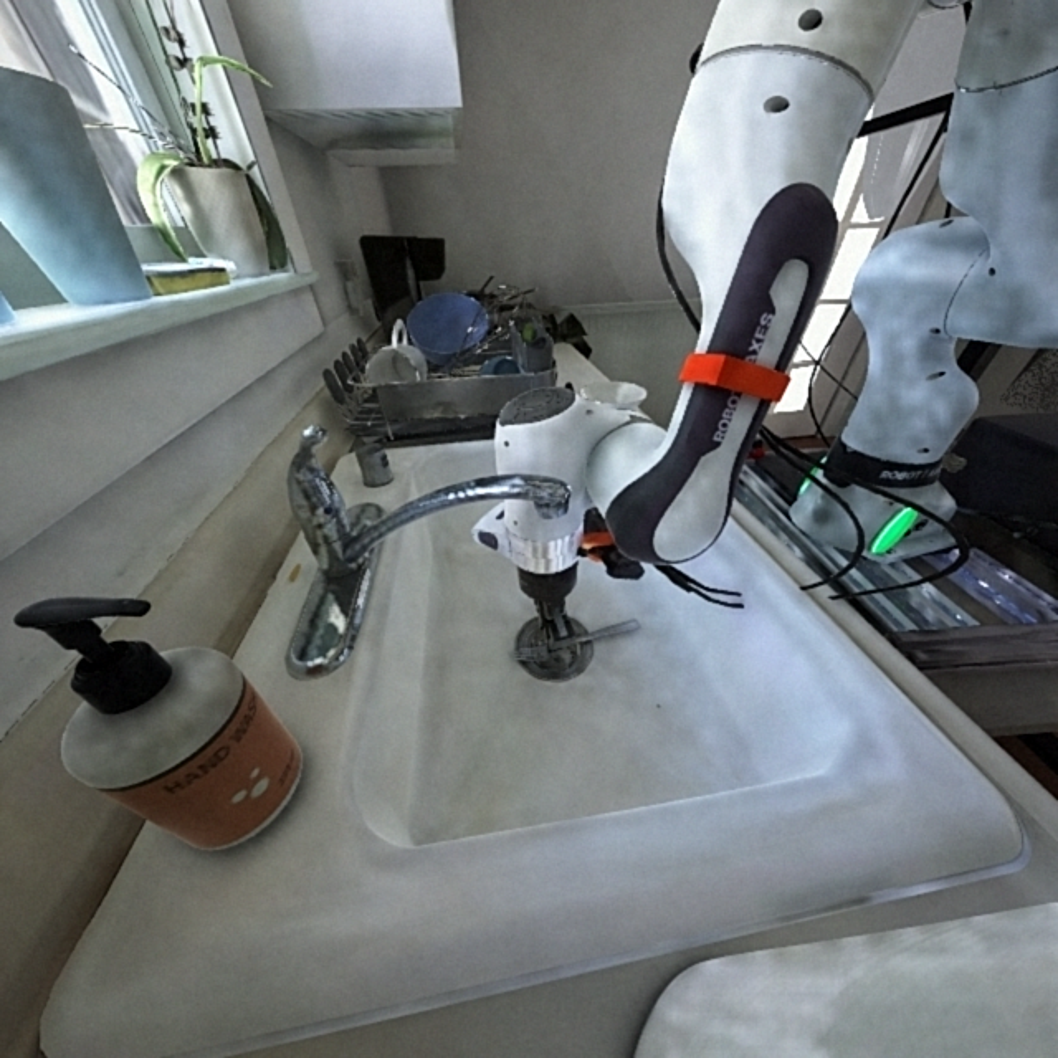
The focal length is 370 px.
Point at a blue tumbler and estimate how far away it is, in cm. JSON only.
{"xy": [55, 151], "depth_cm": 25.8}
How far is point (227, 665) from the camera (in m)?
0.199
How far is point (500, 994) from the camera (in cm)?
18.4
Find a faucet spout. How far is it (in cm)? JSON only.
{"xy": [549, 498], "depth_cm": 25.7}
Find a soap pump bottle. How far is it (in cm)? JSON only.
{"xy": [162, 752], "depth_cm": 16.5}
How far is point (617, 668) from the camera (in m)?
0.524
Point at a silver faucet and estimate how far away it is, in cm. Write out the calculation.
Position in the image: (316, 630)
Edges: (325, 676), (344, 509)
Apparent span = √((344 - 325)² + (676 - 509)²) = 168 px
Physical span ≈ 15.3 cm
Distance from the camera = focal length × physical span / apparent span = 370 × 15.3 / 168 = 33.7 cm
